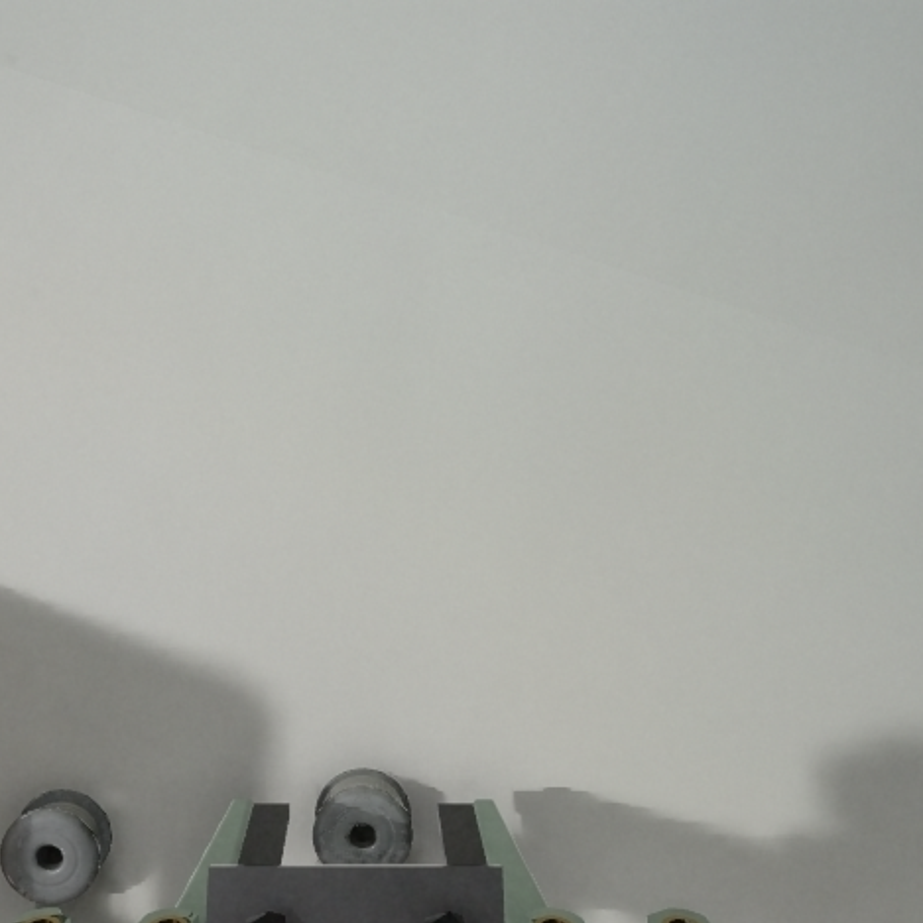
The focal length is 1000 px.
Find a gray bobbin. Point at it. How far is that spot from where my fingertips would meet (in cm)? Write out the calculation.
Where the fingertips would meet: at (363, 853), depth ≈ 20.8 cm
Gray bobbin: at (376, 847), depth ≈ 21.7 cm
Ahead = object depth - fingertip depth = 21.7 - 20.8 = 0.9 cm
Right of the fingertips ≈ 0.3 cm
Down from the fingertips ≈ 0.2 cm
Total distance = √(ahead² + right² + down²) = √(0.9² + 0.3² + 0.2²) = 1.0 cm
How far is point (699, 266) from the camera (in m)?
0.22
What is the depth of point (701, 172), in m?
0.22
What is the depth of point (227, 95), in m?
0.21
